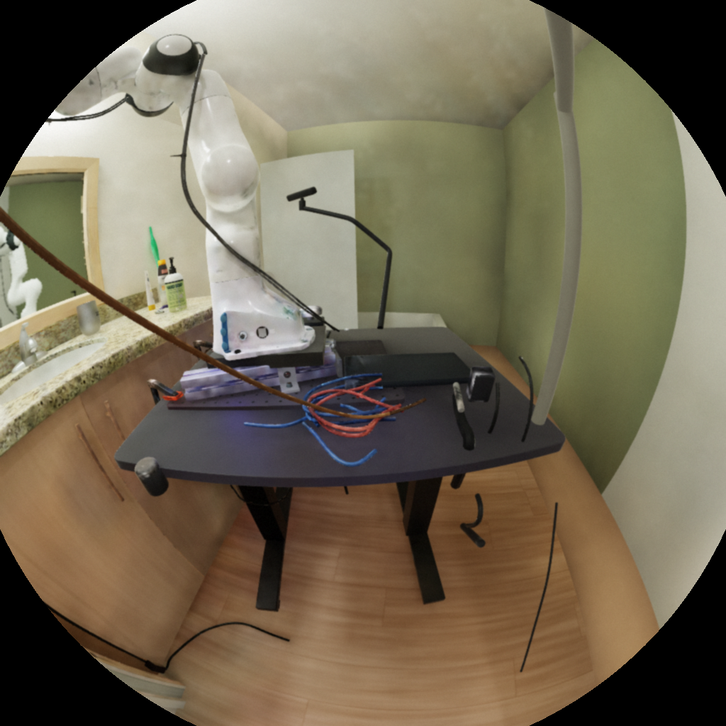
[INFO] the green soap pump bottle seen at <177, 296> z distance from camera: 731 millimetres
[INFO] farther of point <183, 540> and point <142, 566>: Point <183, 540>
[INFO] point <190, 346> distance from lens: 144 millimetres
[INFO] point <230, 515> camera depth: 881 millimetres
[INFO] the silver cup seen at <88, 322> depth from viewpoint: 573 millimetres
[INFO] farther item, point <179, 551> vs point <266, 314>: Point <179, 551>
